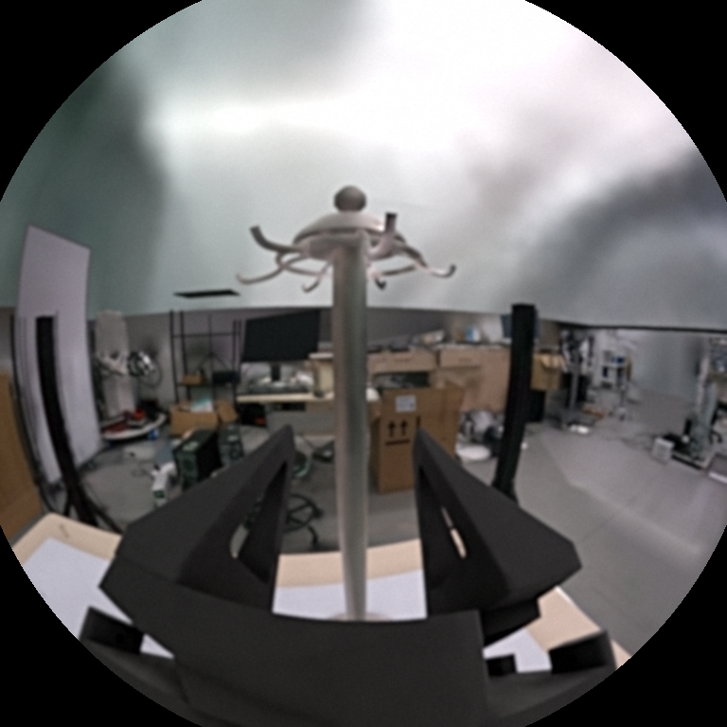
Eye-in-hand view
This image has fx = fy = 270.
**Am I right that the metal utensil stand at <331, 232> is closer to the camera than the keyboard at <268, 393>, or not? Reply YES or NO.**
YES.

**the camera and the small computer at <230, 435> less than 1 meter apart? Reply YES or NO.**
NO.

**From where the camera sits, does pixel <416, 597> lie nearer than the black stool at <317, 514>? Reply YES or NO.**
YES.

